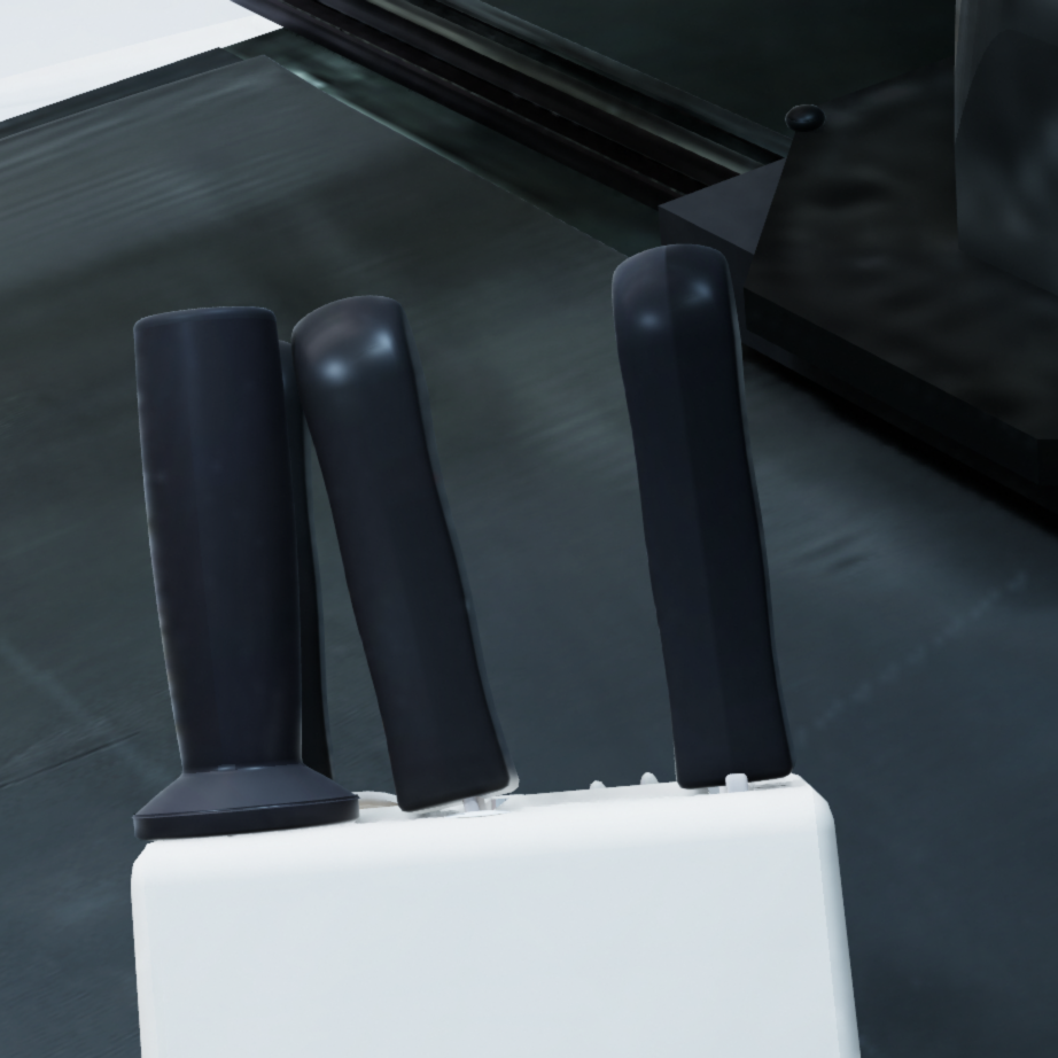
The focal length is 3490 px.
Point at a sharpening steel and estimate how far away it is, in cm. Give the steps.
Position in the image: (196, 380)
Opposite edges: (200, 308), (248, 833)
Size in pixels = sqrt((248 - 200)^2 + (833 - 308)^2) = 527 px
Actual size: about 5.4 cm
Distance = focal length * actual size / size in pixels = 3490 * 5.4 / 527 = 35.8 cm
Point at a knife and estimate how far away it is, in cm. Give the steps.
Position in the image: (708, 613)
Opposite edges: (643, 527), (760, 511)
Size in pixels = sqrt((760 - 643)^2 + (527 - 511)^2) = 118 px
Actual size: about 1.2 cm
Distance = focal length * actual size / size in pixels = 3490 * 1.2 / 118 = 35.5 cm
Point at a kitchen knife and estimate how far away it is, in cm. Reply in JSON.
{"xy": [427, 734], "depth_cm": 35.4}
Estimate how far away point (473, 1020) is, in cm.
34.2
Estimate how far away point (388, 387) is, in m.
0.358
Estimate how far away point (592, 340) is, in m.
0.736
